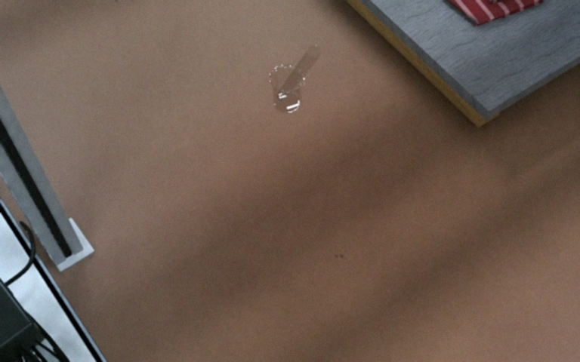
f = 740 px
the clear cylinder at pixel (301,69) depth (from camera) (inches): 38.8
the clear cylinder at pixel (301,69) / point (508,237) distance (inches): 13.7
estimated depth of point (80,171) (inches): 40.3
closer: point (485,352) or point (118,128): point (485,352)
